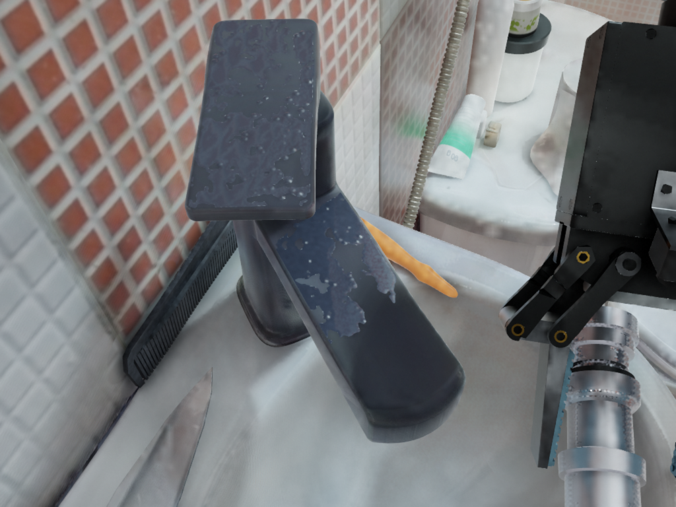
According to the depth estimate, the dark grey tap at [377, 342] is 27.5 cm from the camera.
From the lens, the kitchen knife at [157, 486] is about 35.7 cm away.
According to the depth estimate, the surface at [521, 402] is 44.2 cm from the camera.
